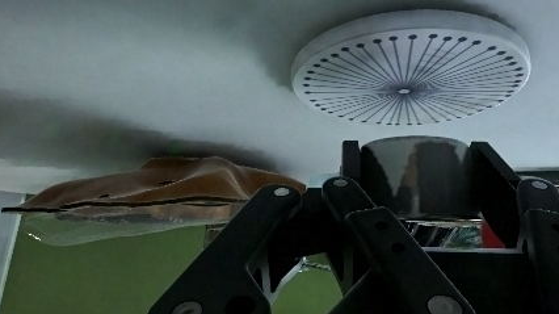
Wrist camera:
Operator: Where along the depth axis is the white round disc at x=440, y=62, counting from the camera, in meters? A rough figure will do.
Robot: 0.14 meters or so.
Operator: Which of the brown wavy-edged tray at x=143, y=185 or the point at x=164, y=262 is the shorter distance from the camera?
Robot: I'd say the brown wavy-edged tray at x=143, y=185.
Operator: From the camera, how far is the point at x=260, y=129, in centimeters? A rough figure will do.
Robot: 27 centimeters or so.
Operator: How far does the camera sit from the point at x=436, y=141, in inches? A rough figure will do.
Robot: 5 inches or so.
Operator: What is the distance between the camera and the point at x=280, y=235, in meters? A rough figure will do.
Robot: Roughly 0.12 meters from the viewpoint.
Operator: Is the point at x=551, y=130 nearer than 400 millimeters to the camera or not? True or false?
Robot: true
